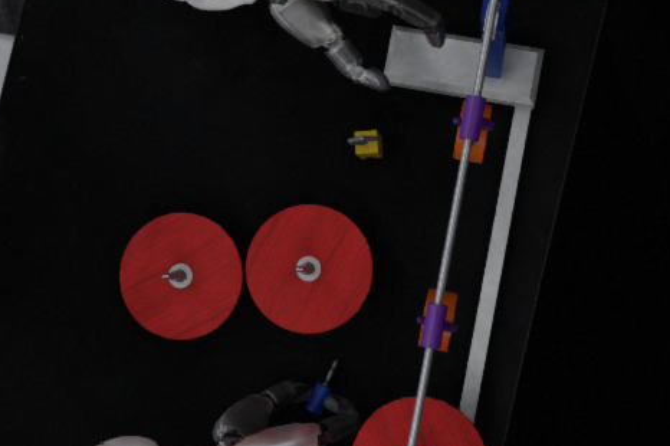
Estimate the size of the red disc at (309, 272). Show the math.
Physical span ≈ 12.4 cm
Edge pixels: (309, 204), (309, 333)
Apparent span = 333 - 204 = 129 px
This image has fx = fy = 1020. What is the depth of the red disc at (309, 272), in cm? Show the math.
Distance = focal length × physical span / apparent span = 1020 × 12.4 / 129 = 98.0 cm
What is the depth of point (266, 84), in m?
1.05
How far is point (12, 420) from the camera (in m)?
1.07
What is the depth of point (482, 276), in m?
1.01
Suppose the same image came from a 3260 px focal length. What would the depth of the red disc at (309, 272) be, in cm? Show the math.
Distance = focal length × physical span / apparent span = 3260 × 12.4 / 129 = 313.4 cm
